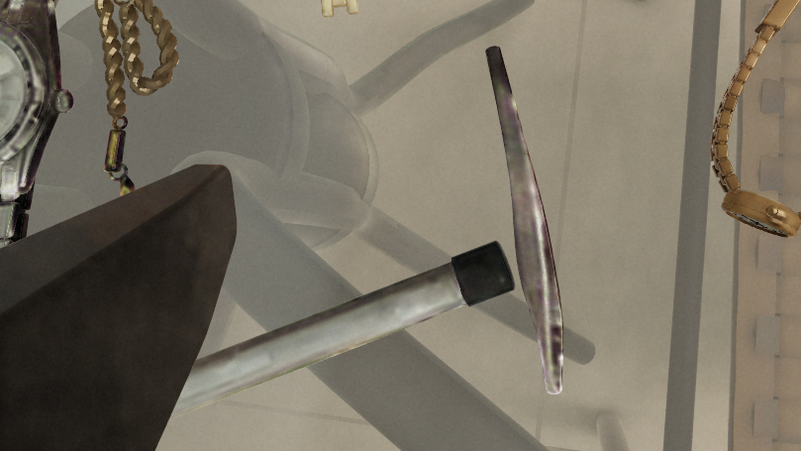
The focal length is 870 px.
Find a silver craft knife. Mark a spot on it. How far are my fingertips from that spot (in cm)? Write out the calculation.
Where the fingertips would meet: pixel (571, 208), depth ≈ 11.2 cm
Silver craft knife: pixel (463, 282), depth ≈ 23.5 cm
Ahead = object depth - fingertip depth = 23.5 - 11.2 = 12.3 cm
Right of the fingertips ≈ -2.0 cm
Down from the fingertips ≈ 3.5 cm
Straight-line distance = sqrt(ahead^2 + right^2 + down^2) = sqrt(12.3^2 + (-2.0)^2 + 3.5^2) = 12.9 cm
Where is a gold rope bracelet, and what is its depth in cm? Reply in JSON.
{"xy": [112, 163], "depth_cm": 25.5}
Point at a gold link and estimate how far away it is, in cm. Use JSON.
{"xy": [335, 1], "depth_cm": 26.1}
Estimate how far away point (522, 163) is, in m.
0.248
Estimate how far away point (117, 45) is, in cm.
26.2
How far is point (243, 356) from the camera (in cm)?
23.6
